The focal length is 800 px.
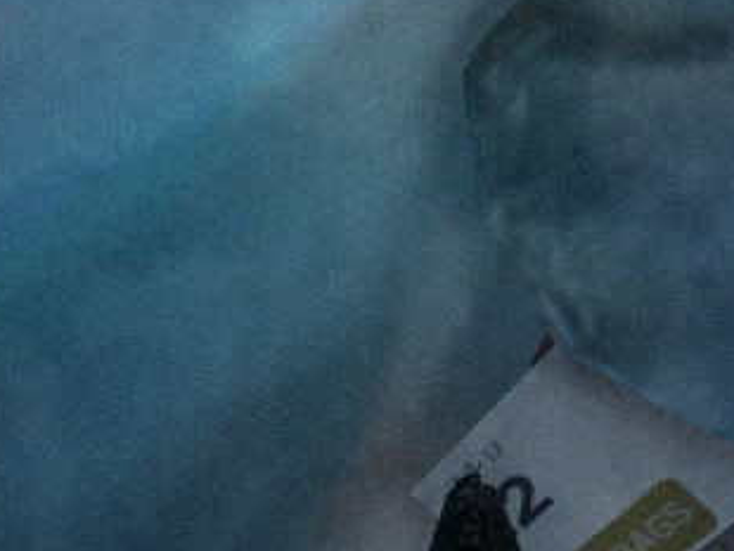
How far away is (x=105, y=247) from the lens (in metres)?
0.08

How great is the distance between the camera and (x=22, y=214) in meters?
0.07

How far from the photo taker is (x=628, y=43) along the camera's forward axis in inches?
4.42

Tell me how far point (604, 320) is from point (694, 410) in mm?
19

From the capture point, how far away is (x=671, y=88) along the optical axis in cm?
10.8

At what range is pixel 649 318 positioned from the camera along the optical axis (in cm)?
11.2

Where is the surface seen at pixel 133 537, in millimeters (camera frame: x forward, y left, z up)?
(102, 29, -33)

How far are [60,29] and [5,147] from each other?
0.042 feet

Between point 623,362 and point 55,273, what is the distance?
0.08 m

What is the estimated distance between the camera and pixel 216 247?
0.10 meters

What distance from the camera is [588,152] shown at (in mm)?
118

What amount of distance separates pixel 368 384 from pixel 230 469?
4.8 centimetres

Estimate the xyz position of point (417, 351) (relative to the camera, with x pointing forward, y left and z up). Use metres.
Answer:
(0.183, -0.012, -0.017)

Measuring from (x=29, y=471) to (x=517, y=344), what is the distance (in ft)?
0.53

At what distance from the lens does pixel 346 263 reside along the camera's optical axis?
14.4 centimetres

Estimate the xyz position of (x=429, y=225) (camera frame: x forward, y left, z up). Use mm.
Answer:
(171, -13, 10)

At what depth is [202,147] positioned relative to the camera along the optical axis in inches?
3.46

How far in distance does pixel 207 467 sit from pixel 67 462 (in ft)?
0.11
